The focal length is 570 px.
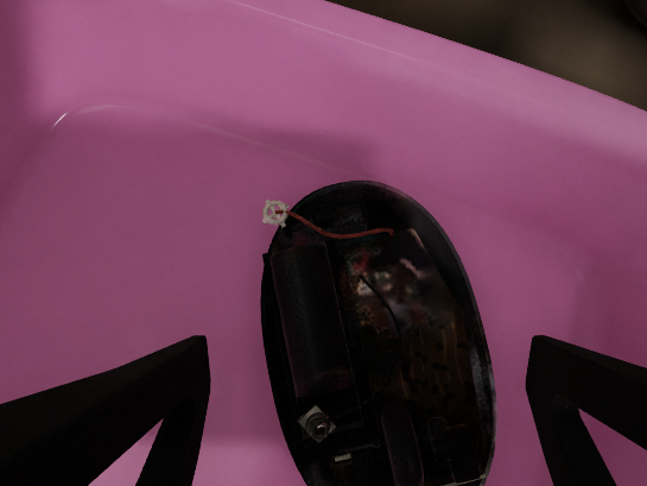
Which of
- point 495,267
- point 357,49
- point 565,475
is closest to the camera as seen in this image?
point 565,475

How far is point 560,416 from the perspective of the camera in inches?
4.54

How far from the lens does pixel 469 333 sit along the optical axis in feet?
0.494

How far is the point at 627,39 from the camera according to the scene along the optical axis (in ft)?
0.569

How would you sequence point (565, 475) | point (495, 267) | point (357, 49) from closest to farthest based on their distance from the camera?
point (565, 475) → point (357, 49) → point (495, 267)

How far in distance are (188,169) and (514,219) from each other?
94mm

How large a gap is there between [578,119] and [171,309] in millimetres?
115

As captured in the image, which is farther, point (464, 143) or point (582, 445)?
point (464, 143)

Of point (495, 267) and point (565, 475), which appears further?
point (495, 267)

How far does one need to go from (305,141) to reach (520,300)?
75mm

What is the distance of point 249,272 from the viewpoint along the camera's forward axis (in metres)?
0.161

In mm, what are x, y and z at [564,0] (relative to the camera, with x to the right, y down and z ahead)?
(75, -75, 176)

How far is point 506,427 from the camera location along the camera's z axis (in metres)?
0.152

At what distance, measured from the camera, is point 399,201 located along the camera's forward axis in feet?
0.513

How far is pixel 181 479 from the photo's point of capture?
0.109 m

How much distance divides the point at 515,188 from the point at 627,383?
0.073 m

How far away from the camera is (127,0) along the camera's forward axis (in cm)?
14.5

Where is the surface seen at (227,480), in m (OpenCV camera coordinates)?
(-0.025, 0.063, 0.151)

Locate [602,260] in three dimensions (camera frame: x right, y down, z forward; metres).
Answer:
(0.075, 0.005, 0.153)

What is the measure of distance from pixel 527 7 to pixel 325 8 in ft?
0.249

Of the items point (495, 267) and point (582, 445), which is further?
point (495, 267)

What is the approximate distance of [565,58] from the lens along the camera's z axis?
17.3 centimetres

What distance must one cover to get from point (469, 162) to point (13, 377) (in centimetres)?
13.6
